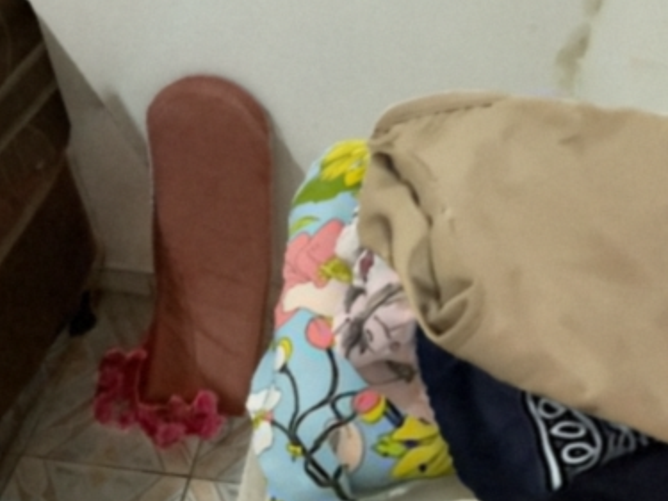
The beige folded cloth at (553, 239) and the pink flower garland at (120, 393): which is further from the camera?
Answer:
the pink flower garland
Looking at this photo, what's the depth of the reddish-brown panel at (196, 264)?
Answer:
140.8 centimeters
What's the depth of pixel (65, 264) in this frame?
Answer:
138.0 centimeters
